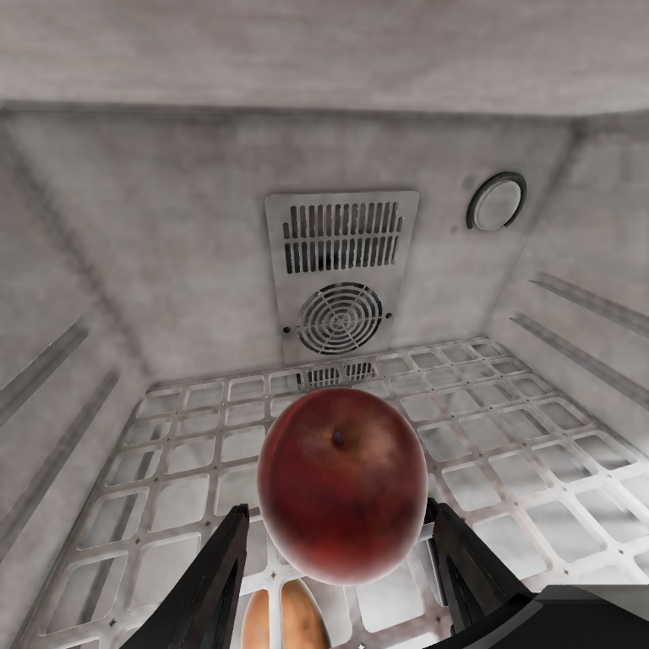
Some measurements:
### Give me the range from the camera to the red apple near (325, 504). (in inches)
3.5

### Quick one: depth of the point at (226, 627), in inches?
2.9

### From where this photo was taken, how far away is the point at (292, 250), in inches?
7.0

